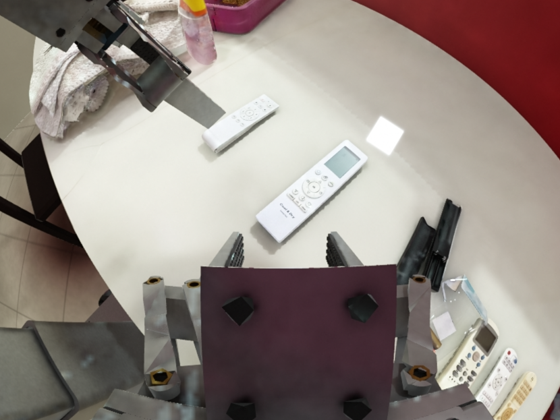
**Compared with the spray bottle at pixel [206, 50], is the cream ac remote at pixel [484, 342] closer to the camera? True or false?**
True.

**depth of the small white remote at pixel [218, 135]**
40.6 centimeters.

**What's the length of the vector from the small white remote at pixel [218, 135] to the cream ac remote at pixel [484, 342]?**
52.3 centimeters.

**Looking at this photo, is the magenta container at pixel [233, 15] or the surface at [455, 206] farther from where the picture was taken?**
The magenta container at pixel [233, 15].

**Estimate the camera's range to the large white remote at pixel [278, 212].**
36.4 centimeters.

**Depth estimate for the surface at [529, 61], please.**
36.8 centimeters.

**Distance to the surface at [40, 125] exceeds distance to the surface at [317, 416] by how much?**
34.8 centimeters.

